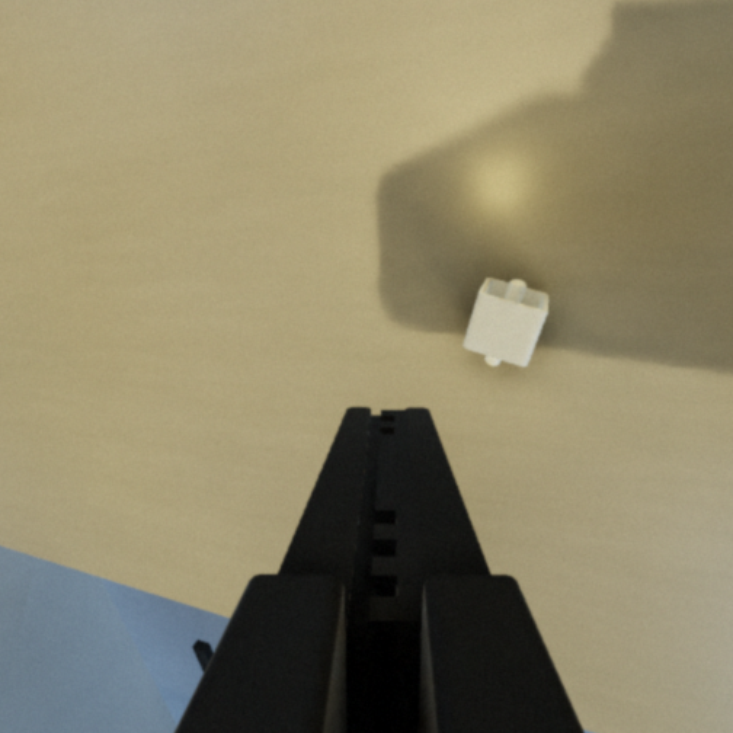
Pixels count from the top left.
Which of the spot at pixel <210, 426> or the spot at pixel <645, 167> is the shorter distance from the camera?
The spot at pixel <645, 167>, it seems.
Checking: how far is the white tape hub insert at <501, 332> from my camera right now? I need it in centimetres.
I'd estimate 10.9 centimeters.
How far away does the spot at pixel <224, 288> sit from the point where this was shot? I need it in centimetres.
I'd estimate 16.3 centimeters.
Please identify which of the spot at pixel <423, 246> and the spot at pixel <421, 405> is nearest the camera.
The spot at pixel <423, 246>, I think.
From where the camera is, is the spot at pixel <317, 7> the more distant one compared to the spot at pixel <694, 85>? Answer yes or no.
Yes
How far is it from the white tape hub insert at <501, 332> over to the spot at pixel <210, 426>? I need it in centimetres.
My estimate is 14.6 centimeters.
